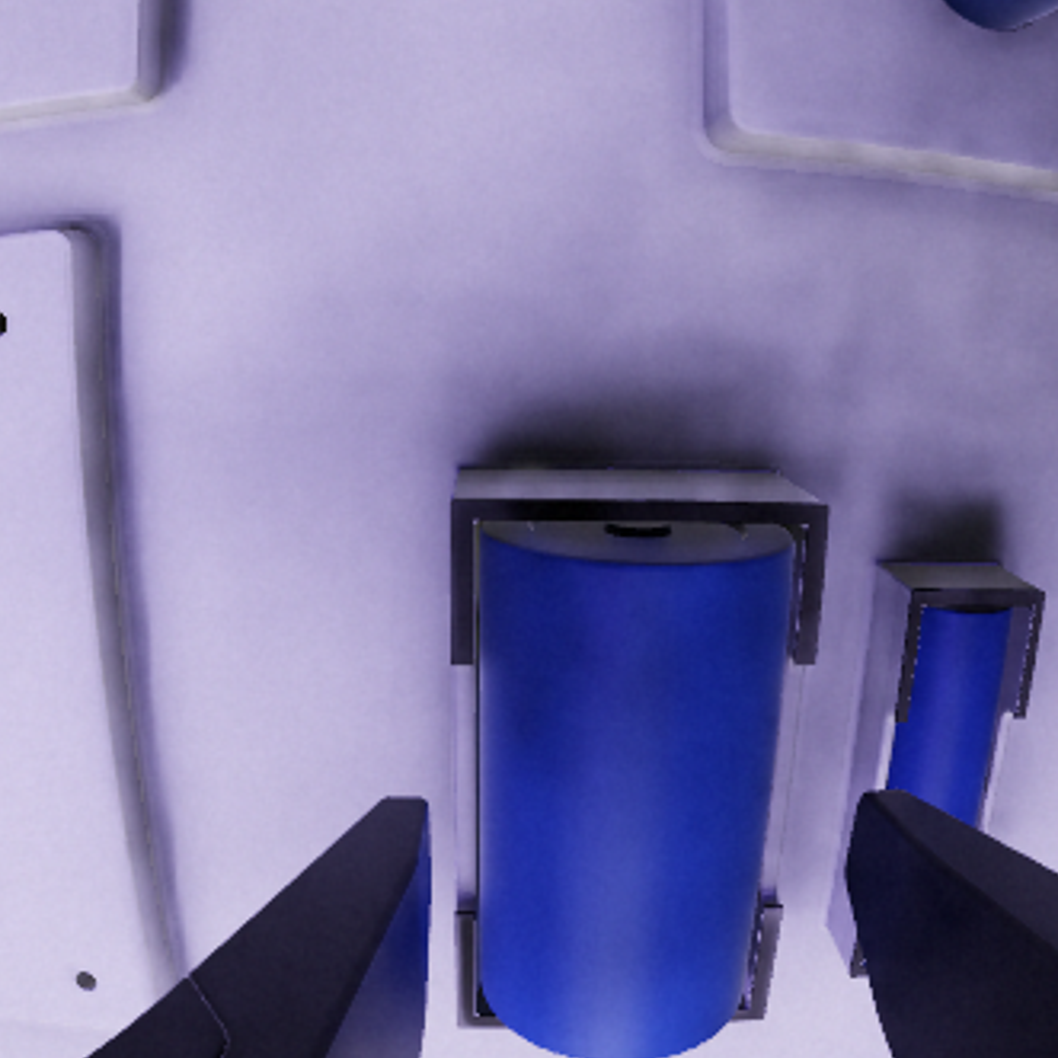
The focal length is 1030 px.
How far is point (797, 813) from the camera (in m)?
0.135
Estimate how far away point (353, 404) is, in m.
0.119
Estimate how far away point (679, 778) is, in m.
0.097
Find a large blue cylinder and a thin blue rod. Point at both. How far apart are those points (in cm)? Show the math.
Large blue cylinder: pixel (570, 682), depth ≈ 9.6 cm
Thin blue rod: pixel (950, 676), depth ≈ 11.4 cm
Gap in the image plane ≈ 4.7 cm
Depth gap = 11.4 - 9.6 = 1.8 cm
Total distance = sqrt(gap in the image plane^2 + depth gap^2) = sqrt(4.7^2 + 1.8^2) = 5.0 cm
